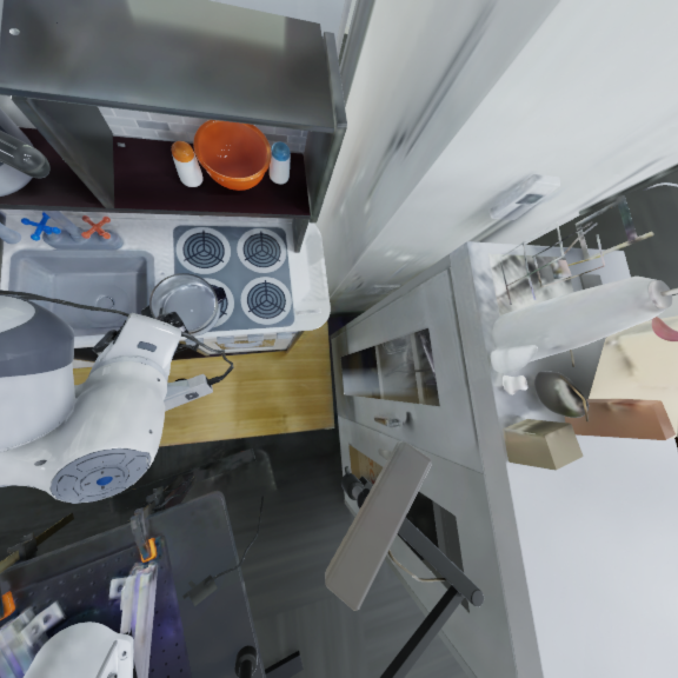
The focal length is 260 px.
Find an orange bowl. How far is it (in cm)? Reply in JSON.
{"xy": [219, 151], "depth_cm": 41.7}
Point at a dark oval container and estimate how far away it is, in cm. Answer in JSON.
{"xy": [557, 386], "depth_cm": 45.6}
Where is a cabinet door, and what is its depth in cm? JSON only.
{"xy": [396, 374], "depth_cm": 82.0}
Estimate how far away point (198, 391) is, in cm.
43.7
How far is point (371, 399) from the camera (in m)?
1.00
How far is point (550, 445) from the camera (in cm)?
39.5
